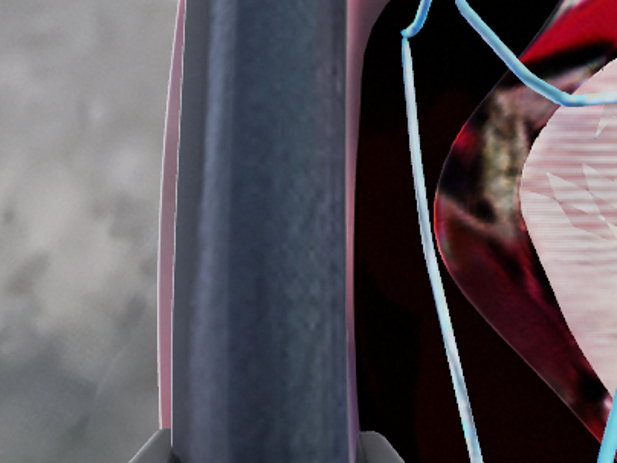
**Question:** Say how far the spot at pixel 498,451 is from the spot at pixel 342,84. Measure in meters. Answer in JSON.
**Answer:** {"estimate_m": 0.376}

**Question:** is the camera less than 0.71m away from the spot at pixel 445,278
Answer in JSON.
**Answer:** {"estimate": true}

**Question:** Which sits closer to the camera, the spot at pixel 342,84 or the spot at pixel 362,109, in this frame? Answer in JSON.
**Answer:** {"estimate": "spot at pixel 342,84"}

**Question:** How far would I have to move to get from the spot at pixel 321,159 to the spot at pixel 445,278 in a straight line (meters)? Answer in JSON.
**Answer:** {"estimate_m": 0.369}

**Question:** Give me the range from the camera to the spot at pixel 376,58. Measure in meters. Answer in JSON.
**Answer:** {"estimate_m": 0.467}

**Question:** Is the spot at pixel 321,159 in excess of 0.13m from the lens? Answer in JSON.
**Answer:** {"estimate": false}

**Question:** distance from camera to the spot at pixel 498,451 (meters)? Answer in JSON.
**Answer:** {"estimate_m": 0.431}

